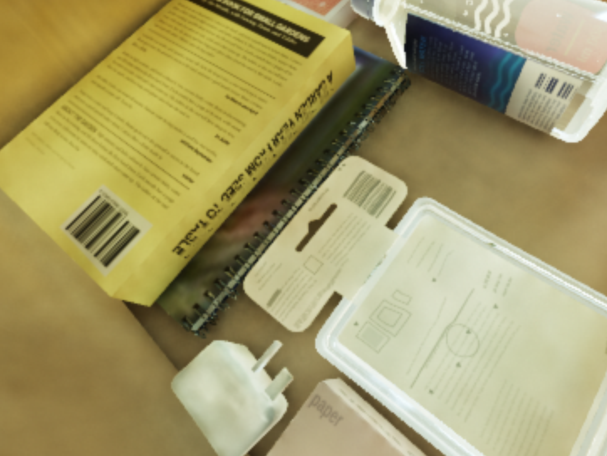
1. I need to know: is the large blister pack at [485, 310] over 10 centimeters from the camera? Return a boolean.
true
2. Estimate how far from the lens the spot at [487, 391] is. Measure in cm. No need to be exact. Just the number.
15
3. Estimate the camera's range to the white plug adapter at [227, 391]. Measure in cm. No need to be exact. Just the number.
16
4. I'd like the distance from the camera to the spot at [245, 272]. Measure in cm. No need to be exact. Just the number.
23
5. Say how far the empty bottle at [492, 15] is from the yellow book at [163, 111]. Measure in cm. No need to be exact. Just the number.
20
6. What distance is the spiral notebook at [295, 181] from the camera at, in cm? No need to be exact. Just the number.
23
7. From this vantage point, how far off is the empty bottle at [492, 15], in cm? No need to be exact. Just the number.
18
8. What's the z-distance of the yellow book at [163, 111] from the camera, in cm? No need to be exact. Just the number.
23
